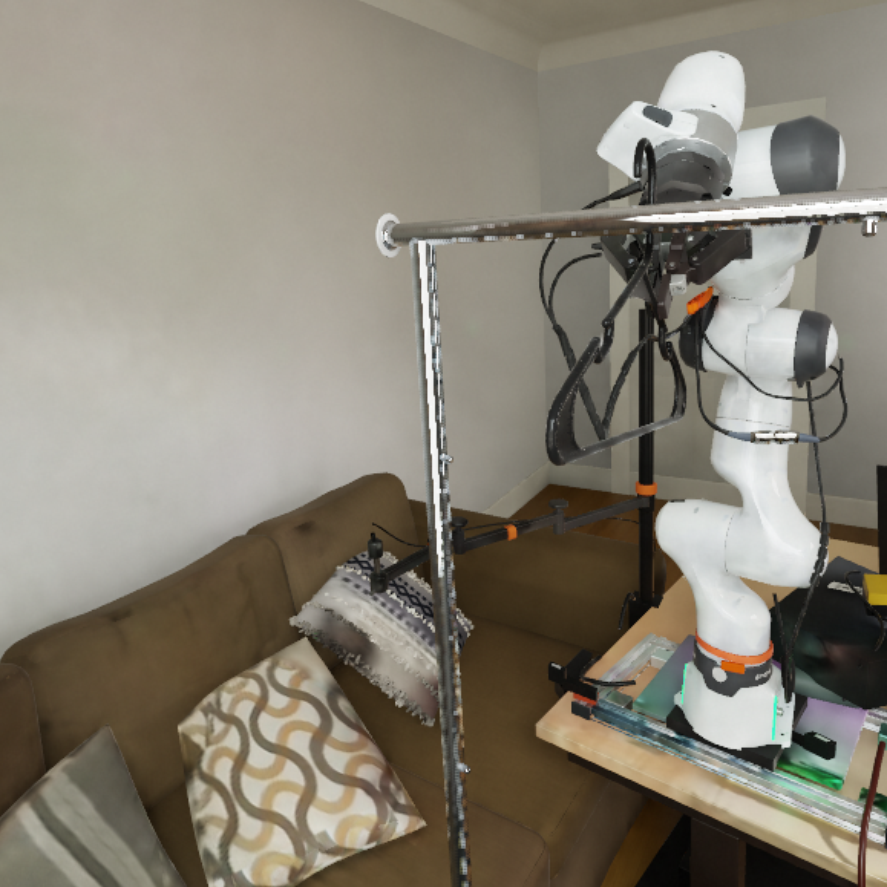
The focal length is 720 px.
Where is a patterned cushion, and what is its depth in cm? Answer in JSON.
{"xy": [325, 788], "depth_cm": 143.5}
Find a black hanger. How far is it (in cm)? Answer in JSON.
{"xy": [561, 417], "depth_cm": 43.6}
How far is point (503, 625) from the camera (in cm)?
221.6
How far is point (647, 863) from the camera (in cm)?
186.3
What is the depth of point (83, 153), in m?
1.84
